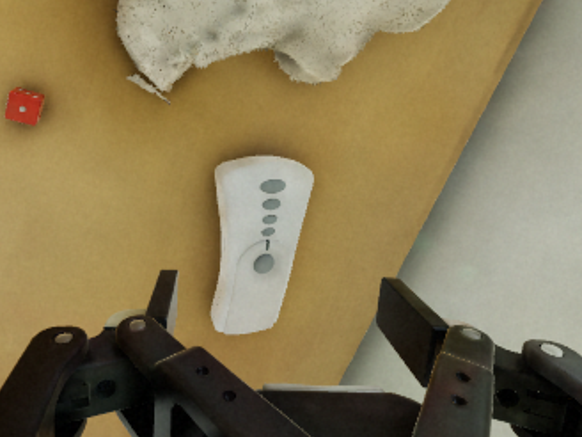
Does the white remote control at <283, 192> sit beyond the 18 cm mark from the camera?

Yes

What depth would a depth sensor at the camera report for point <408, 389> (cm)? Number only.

37.9

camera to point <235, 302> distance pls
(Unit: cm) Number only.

25.4

